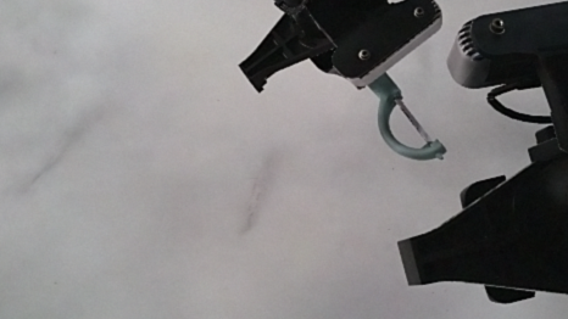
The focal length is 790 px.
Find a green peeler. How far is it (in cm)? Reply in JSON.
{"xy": [389, 94], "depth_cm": 62.5}
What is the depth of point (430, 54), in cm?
78.0
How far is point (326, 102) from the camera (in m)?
0.725
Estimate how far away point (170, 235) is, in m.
0.607
